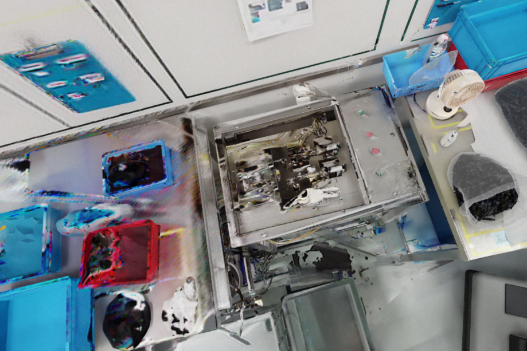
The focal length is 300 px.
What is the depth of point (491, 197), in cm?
101.6
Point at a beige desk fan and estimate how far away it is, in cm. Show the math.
Pixel: (457, 93)
Edges: (427, 112), (477, 73)
Apparent size = sqrt((477 - 427)^2 + (112 - 73)^2) = 63 px
Actual size: about 22.1 cm
Depth = focal length * actual size / apparent size = 300 * 22.1 / 63 = 105.2 cm
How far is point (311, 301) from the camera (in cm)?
171.6
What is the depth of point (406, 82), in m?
1.22
